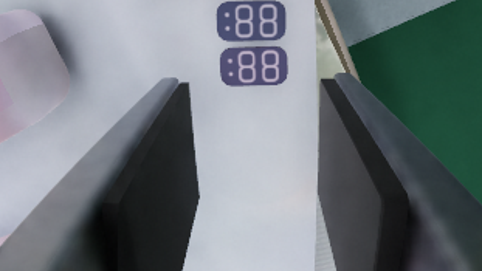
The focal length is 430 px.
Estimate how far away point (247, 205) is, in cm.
13.1
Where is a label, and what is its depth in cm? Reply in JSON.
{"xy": [271, 27], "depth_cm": 10.9}
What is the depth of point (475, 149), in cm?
96.9
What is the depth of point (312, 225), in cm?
13.4
